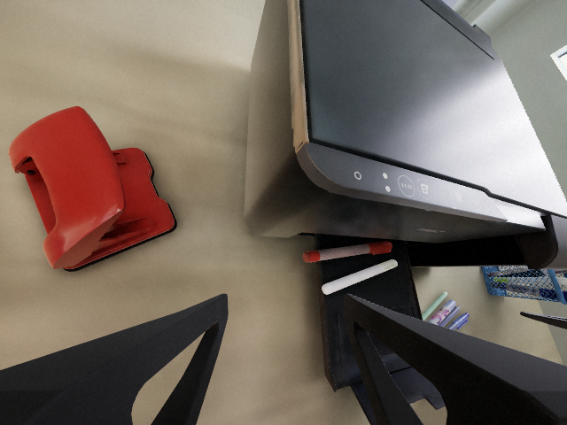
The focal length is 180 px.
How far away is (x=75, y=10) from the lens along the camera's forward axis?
235 millimetres

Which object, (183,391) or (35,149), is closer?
(183,391)

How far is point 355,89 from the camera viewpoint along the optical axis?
0.113 meters

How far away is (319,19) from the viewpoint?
0.389 feet

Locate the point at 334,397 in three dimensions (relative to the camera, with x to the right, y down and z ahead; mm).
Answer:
(62, 224, 222)

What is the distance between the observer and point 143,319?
6.93 inches

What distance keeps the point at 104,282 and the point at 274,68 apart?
245 millimetres

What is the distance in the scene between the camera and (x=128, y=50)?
0.808ft

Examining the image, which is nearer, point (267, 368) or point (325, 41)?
point (325, 41)

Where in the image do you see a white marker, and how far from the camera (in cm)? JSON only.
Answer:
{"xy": [348, 281], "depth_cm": 22.9}

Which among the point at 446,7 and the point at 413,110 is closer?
the point at 413,110

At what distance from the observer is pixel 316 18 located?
4.63 inches

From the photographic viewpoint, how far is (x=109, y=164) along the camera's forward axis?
12.9cm

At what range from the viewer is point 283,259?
0.247 metres

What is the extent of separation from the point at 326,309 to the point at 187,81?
36.4 cm

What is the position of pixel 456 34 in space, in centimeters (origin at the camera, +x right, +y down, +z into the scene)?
(22.1, -22.7, 23.4)

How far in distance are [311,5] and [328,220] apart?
0.479 ft

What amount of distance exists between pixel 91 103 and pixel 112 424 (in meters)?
0.307

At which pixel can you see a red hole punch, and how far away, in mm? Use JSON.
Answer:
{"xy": [96, 194], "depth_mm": 126}

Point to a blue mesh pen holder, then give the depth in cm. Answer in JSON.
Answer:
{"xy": [553, 278], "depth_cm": 33.1}

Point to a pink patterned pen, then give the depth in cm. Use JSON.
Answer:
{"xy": [435, 317], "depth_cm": 31.3}
